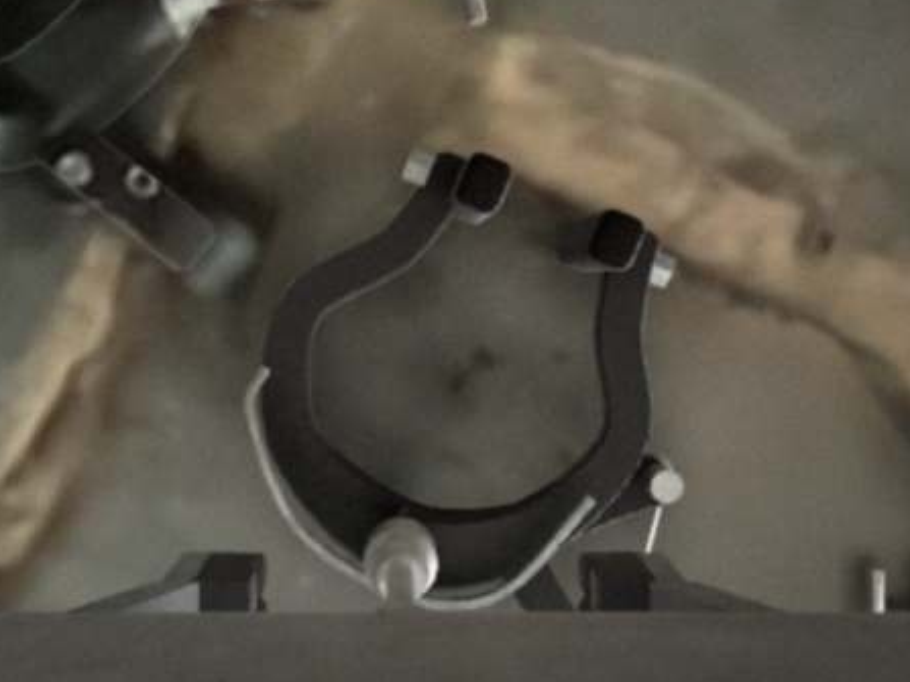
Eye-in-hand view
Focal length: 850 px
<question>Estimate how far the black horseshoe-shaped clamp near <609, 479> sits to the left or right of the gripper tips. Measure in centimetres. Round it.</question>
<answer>Right: 5 centimetres.</answer>
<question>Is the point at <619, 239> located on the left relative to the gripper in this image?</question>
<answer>No.</answer>
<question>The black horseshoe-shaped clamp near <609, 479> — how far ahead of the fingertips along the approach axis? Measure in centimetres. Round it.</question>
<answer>5 centimetres.</answer>
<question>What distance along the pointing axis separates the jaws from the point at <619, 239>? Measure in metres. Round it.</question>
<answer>0.04 metres.</answer>
